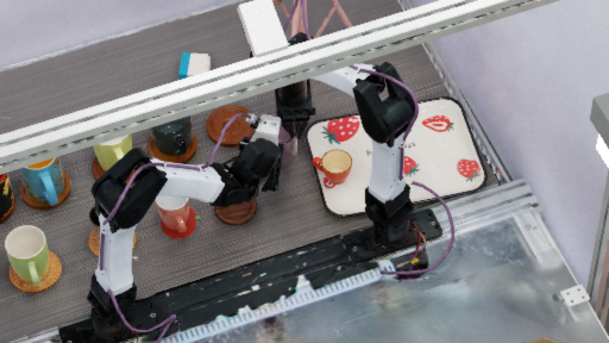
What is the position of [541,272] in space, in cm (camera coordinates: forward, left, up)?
(347.6, -48.1, -20.4)

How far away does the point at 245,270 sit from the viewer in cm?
350.2

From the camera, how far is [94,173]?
365.4cm

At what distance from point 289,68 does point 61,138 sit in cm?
35.1

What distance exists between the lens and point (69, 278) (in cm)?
350.6

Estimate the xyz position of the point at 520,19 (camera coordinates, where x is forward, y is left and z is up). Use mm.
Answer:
(3359, -423, 297)

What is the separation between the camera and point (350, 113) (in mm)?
3749

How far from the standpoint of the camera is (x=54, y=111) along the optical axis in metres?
3.78

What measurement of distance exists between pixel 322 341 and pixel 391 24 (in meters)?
0.99

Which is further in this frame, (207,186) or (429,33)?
(207,186)

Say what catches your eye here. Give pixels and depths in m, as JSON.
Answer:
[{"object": "light green cup", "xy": [23, 242], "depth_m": 3.489}, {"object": "pink stand", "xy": [334, 2], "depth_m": 3.745}]

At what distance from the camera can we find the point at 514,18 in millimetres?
3389

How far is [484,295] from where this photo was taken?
3.44m

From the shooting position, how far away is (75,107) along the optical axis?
12.409 feet

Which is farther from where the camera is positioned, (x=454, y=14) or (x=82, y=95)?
(x=82, y=95)

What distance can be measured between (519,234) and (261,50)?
1.16m

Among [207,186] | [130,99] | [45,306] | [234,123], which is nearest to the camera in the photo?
[130,99]

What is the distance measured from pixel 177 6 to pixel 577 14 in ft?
3.87
